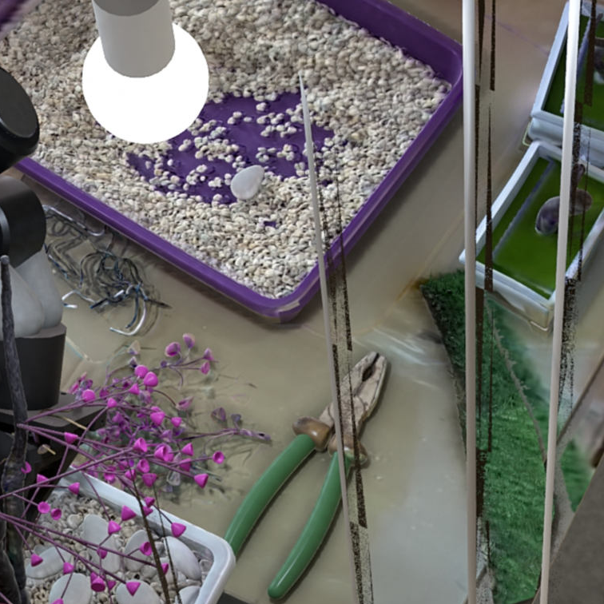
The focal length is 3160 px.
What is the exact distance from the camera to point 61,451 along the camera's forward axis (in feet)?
6.194

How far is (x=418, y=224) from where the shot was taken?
7.126 ft

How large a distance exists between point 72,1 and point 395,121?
0.830 feet

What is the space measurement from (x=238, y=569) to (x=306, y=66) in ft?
1.221

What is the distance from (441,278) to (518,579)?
0.224 metres

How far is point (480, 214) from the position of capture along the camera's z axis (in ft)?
7.129

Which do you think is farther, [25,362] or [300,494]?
[300,494]

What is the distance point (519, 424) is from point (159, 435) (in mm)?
239

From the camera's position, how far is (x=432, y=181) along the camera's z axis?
218.6cm

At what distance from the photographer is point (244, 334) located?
7.027 feet

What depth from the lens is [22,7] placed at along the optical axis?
2237 mm

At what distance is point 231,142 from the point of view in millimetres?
2201

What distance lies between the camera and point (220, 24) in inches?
87.57

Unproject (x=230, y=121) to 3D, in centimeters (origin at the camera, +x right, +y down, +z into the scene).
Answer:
(-5.0, -12.5, 220.2)

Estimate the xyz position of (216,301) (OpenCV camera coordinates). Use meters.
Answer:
(-0.059, 0.000, 2.154)

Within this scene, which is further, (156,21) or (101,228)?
(101,228)

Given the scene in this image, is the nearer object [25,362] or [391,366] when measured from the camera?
[25,362]

